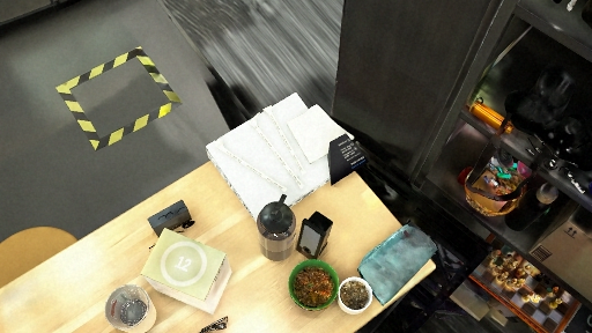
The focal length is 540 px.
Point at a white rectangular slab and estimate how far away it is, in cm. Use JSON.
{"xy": [320, 131], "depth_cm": 145.4}
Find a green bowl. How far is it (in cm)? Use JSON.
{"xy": [291, 287], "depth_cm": 128.4}
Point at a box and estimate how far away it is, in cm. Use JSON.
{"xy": [200, 266], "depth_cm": 118.1}
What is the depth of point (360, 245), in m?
1.372
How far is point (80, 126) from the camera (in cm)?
264.5
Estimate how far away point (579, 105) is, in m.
1.424
